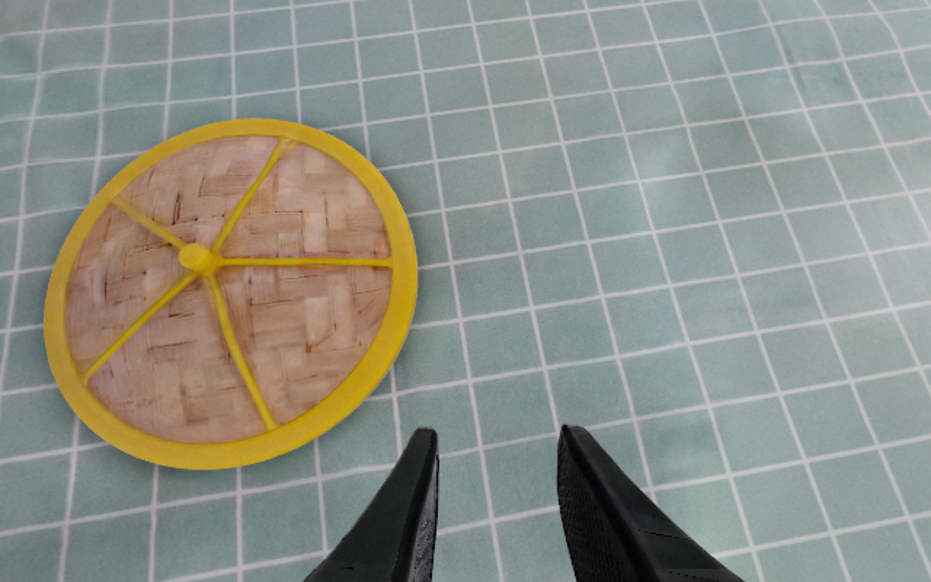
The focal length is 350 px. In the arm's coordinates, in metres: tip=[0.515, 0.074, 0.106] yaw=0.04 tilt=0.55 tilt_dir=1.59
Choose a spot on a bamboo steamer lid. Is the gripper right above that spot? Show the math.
Bamboo steamer lid: at (281, 285)
Where the gripper would land: (476, 408)
Offset right in the image ≈ -0.111 m
Offset up in the image ≈ 0.069 m
Image right, in the arm's axes = (cos(yaw), sin(yaw)) = (cos(0.04), sin(0.04)) = (0.999, 0.040)
Image up, in the arm's axes = (-sin(yaw), cos(yaw)) = (-0.040, 0.999)
Move = offset right × image right + offset up × image up = -0.111 × (0.999, 0.040) + 0.069 × (-0.040, 0.999) = (-0.114, 0.064) m
Goal = tip + move = (0.515, 0.074) + (-0.114, 0.064) = (0.401, 0.138) m
Distance to move = √((-0.114)² + 0.064²) = 0.131 m
Lined up (within 0.02 m)? 0.131 ≥ 0.02, so no
